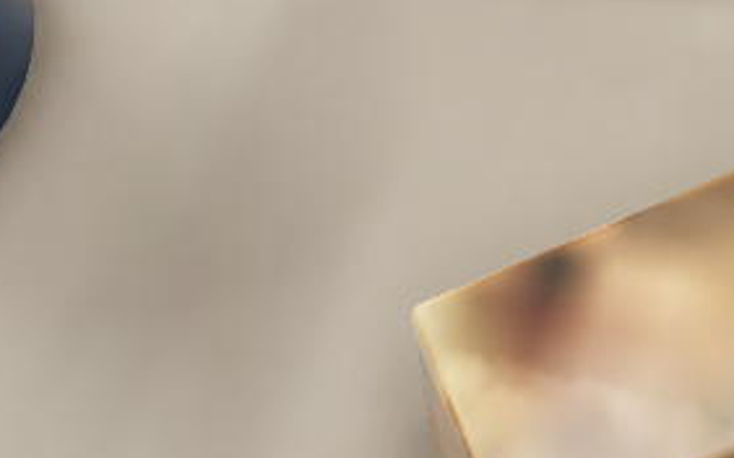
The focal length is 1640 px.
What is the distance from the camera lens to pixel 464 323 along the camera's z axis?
0.218 metres

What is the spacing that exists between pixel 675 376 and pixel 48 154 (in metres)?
0.128

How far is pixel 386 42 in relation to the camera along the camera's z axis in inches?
11.34

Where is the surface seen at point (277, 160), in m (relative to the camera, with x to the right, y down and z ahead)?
(-0.015, -0.012, 0.280)

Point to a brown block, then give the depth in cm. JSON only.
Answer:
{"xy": [732, 420], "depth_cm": 20.5}

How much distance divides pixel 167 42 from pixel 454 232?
0.219 feet

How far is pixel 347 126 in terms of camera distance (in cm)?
28.1

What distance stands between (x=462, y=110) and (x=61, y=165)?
70 mm

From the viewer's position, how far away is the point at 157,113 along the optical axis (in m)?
0.289

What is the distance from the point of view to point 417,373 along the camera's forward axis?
0.843 feet

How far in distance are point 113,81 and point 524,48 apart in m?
0.073

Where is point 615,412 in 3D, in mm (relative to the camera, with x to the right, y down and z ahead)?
(31, 23, 208)

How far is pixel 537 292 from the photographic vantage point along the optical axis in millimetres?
218

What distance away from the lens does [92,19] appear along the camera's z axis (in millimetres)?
302

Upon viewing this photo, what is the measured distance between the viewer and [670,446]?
20.5 cm
